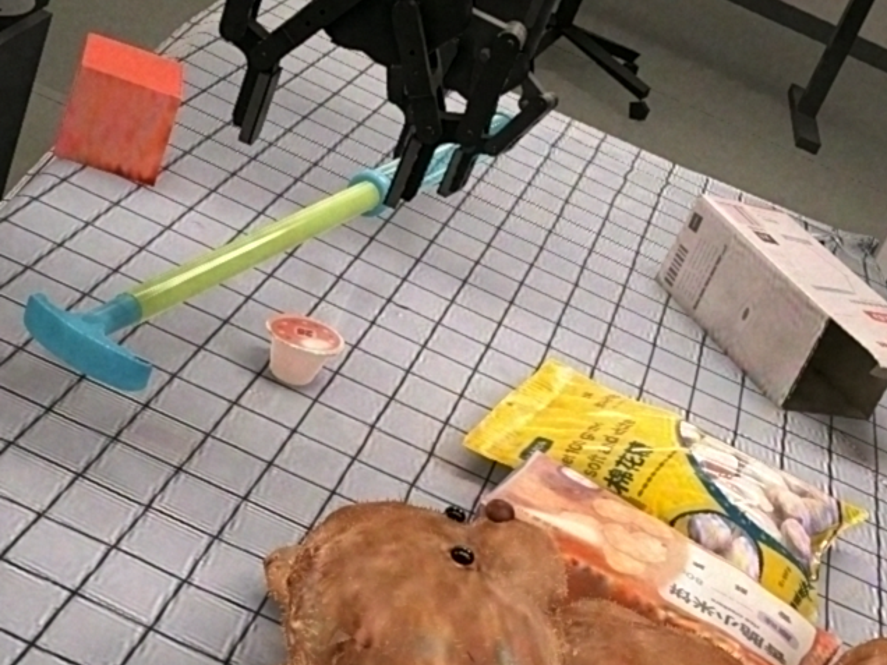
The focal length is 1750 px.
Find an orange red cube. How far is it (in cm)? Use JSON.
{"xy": [116, 102], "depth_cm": 120.0}
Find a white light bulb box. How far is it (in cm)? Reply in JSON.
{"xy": [820, 304], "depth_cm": 133.6}
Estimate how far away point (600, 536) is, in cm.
97.5
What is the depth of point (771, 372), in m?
1.370
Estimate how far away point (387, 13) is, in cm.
81.9
